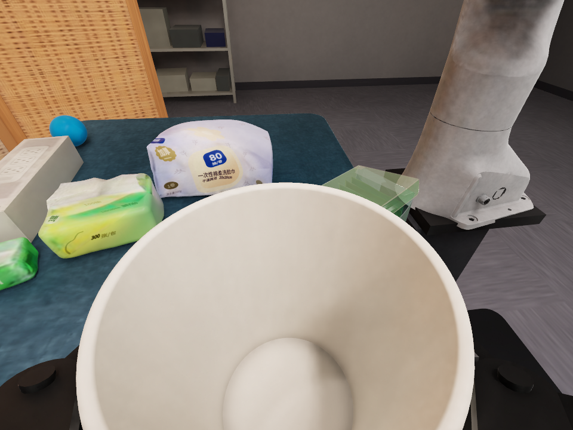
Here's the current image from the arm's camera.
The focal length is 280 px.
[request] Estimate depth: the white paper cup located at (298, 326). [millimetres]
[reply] 123mm
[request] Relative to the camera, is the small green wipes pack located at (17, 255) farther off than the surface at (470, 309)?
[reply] no
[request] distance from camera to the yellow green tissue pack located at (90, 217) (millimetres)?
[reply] 382mm
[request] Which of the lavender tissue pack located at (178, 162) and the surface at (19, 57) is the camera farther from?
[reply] the surface at (19, 57)
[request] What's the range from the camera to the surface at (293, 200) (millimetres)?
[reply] 87mm
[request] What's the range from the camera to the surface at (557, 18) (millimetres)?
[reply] 341mm
